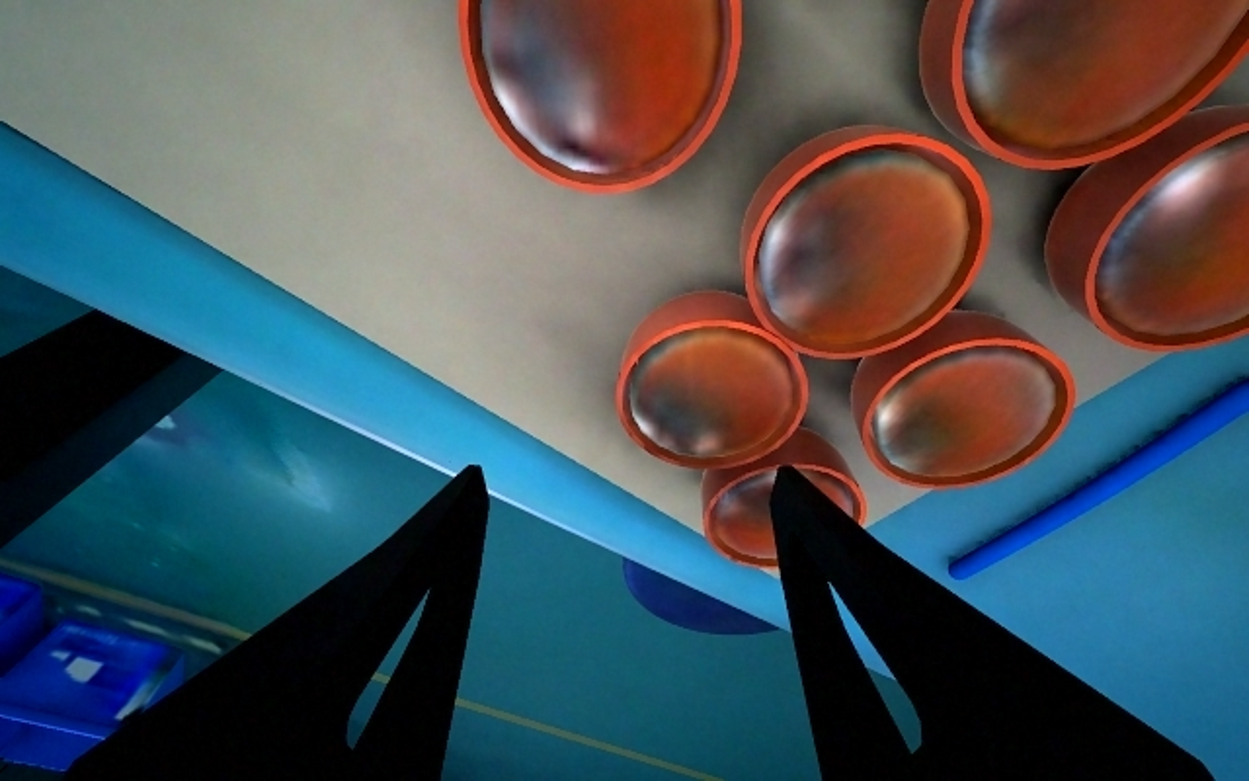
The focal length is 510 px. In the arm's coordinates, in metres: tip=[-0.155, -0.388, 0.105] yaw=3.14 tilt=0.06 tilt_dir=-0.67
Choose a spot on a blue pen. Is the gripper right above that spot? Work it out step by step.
Blue pen: pixel (1031, 532)
Where the gripper would land: (634, 395)
Error right in the picture ≈ 0.173 m
Error up in the picture ≈ -0.090 m
Picture right, in the arm's axes = (cos(yaw), sin(yaw)) = (cos(3.14), sin(3.14)) = (-1.000, 0.002)
Picture up, in the arm's axes = (-sin(yaw), cos(yaw)) = (-0.002, -1.000)
Move = error right · picture right + error up · picture up = 0.173 · (-1.000, 0.002) + (-0.090) · (-0.002, -1.000) = (-0.173, 0.090) m
New position = tip + move = (-0.155, -0.388) + (-0.173, 0.090) = (-0.328, -0.298) m
Distance to move = √((-0.173)² + 0.090²) = 0.195 m
Lined up (within 0.02 m)? 0.195 ≥ 0.02, so no
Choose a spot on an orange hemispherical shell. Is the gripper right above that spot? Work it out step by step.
Orange hemispherical shell: pixel (717, 371)
Where the gripper would land: (634, 395)
Error right in the picture ≈ 0.024 m
Error up in the picture ≈ 0.010 m
Picture right, in the arm's axes = (cos(yaw), sin(yaw)) = (cos(3.14), sin(3.14)) = (-1.000, 0.002)
Picture up, in the arm's axes = (-sin(yaw), cos(yaw)) = (-0.002, -1.000)
Move = error right · picture right + error up · picture up = 0.024 · (-1.000, 0.002) + 0.010 · (-0.002, -1.000) = (-0.024, -0.010) m
New position = tip + move = (-0.155, -0.388) + (-0.024, -0.010) = (-0.179, -0.398) m
Distance to move = √((-0.024)² + (-0.010)²) = 0.026 m
Lined up (within 0.02 m)? 0.026 ≥ 0.02, so no
